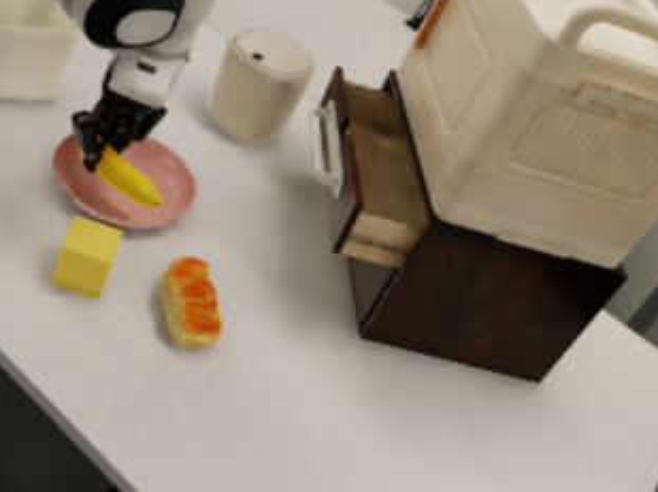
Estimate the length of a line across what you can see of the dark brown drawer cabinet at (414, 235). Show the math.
Actual span ≈ 42.7 cm
Edge pixels: (308, 145), (560, 359)
Span in pixels = √((560 - 308)² + (359 - 145)²) = 331 px
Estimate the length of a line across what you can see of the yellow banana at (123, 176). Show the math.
Actual span ≈ 9.8 cm
Edge pixels: (102, 158), (159, 207)
Span in pixels = √((159 - 102)² + (207 - 158)²) = 75 px
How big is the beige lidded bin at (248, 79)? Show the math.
Actual span ≈ 18.1 cm
Edge pixels: (232, 135), (282, 36)
Span in pixels = √((282 - 232)² + (135 - 36)²) = 111 px
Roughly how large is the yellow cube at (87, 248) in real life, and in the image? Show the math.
Actual span ≈ 8.3 cm
Edge pixels: (73, 291), (97, 223)
Span in pixels = √((97 - 73)² + (291 - 223)²) = 72 px
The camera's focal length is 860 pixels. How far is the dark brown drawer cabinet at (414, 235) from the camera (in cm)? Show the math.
Depth = focal length · actual span / span in pixels = 860 · 42.7 / 331 = 110.9 cm
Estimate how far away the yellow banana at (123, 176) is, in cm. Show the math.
Depth = focal length · actual span / span in pixels = 860 · 9.8 / 75 = 112.4 cm
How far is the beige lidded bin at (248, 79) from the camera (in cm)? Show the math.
Depth = focal length · actual span / span in pixels = 860 · 18.1 / 111 = 140.2 cm
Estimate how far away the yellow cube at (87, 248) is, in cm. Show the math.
Depth = focal length · actual span / span in pixels = 860 · 8.3 / 72 = 99.1 cm
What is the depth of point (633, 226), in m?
0.994
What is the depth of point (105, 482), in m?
1.667
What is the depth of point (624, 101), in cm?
89.2
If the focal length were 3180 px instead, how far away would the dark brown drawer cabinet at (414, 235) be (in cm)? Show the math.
Depth = focal length · actual span / span in pixels = 3180 · 42.7 / 331 = 410.2 cm
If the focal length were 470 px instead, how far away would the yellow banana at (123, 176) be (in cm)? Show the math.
Depth = focal length · actual span / span in pixels = 470 · 9.8 / 75 = 61.4 cm
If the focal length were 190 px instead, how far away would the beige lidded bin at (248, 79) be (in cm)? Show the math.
Depth = focal length · actual span / span in pixels = 190 · 18.1 / 111 = 31.0 cm
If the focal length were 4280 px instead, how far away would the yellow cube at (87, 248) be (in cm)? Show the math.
Depth = focal length · actual span / span in pixels = 4280 · 8.3 / 72 = 493.4 cm
